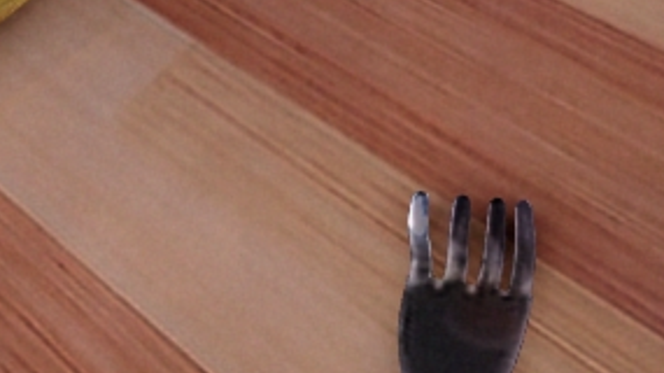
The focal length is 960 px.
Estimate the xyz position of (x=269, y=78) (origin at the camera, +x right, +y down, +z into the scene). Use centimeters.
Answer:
(-1.5, -2.6, 23.0)

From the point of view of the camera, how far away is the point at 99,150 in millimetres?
226

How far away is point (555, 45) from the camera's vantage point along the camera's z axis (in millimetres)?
223

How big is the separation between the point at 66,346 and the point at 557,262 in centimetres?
10.3

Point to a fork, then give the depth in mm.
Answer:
(450, 357), 184 mm

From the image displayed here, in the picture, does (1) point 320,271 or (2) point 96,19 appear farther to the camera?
(2) point 96,19

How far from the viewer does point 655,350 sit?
18.2 centimetres

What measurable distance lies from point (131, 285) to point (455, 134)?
7.9 centimetres

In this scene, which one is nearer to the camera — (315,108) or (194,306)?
(194,306)

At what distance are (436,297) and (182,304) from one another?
0.053 meters

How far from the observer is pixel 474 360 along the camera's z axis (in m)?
0.183

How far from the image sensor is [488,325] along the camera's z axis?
0.187m

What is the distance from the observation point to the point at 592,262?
19.3 cm

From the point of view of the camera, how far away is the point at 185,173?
0.219 metres

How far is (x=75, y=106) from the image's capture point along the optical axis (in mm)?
234

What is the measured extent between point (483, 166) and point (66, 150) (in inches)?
3.88

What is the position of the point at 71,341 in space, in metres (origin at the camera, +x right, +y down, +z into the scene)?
(-0.055, 0.032, 0.200)

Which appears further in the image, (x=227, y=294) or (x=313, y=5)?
(x=313, y=5)
